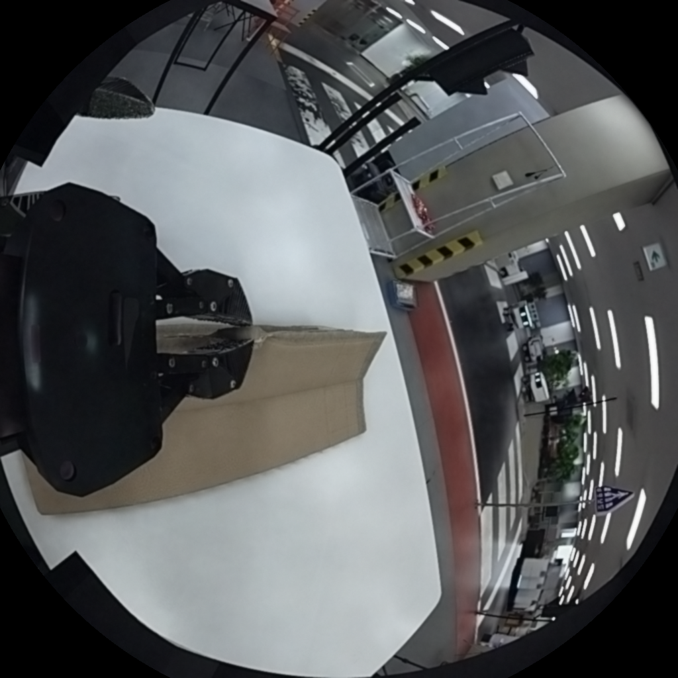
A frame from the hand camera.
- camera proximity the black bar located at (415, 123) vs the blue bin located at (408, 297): black bar
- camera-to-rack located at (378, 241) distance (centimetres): 196.3
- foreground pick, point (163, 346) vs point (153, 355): point (153, 355)
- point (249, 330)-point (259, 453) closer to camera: point (249, 330)
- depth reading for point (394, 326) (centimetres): 196.1
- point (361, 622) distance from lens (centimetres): 26.6
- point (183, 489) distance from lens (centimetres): 18.4
